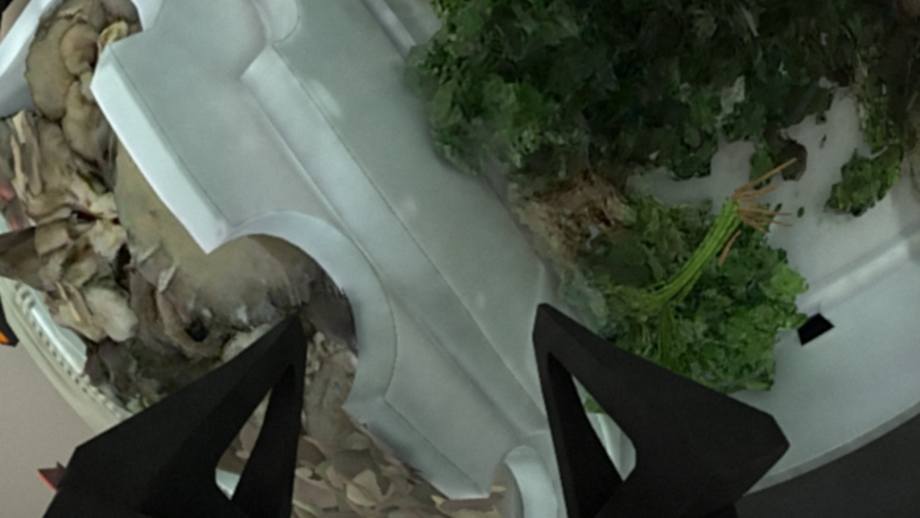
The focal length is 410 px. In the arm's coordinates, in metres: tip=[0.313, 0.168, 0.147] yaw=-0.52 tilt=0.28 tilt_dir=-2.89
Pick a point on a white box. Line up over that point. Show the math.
White box: pixel (198, 89)
Where the gripper would land: (461, 115)
Error right in the image ≈ -0.104 m
Error up in the image ≈ 0.049 m
Image right, in the arm's axes = (cos(yaw), sin(yaw)) = (cos(-0.52), sin(-0.52)) = (0.868, -0.497)
Image up, in the arm's axes = (-sin(yaw), cos(yaw)) = (0.497, 0.868)
Move = error right × image right + error up × image up = -0.104 × (0.868, -0.497) + 0.049 × (0.497, 0.868) = (-0.066, 0.094) m
New position = tip + move = (0.313, 0.168) + (-0.066, 0.094) = (0.247, 0.262) m
Length of the move = √((-0.066)² + 0.094²) = 0.115 m
Lined up to begin with (within 0.02 m)? 0.115 ≥ 0.02, so no
